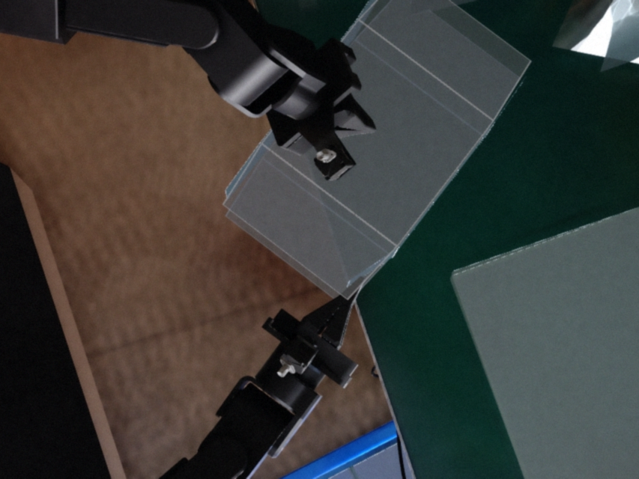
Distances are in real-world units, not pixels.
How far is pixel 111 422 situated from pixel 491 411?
87.8 centimetres

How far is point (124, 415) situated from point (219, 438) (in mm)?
851

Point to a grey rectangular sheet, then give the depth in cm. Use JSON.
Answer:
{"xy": [488, 260], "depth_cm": 203.0}

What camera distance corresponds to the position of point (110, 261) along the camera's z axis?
2.778 m

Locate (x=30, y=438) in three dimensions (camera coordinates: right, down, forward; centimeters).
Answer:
(-37.2, 25.7, 250.6)

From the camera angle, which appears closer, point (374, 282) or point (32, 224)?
point (374, 282)

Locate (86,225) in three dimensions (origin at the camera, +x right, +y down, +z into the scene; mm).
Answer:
(-333, -20, 2784)

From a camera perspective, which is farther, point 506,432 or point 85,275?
point 85,275

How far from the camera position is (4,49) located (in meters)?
2.815

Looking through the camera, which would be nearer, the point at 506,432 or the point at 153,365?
the point at 506,432

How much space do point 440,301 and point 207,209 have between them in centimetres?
81.9

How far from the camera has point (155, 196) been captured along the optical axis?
9.152ft

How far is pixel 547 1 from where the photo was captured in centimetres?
206.6

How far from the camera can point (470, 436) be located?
2010 mm

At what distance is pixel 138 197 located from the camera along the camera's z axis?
9.151 feet

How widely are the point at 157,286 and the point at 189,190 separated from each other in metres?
0.145

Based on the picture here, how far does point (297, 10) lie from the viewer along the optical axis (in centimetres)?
206.5

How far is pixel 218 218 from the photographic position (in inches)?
109.68
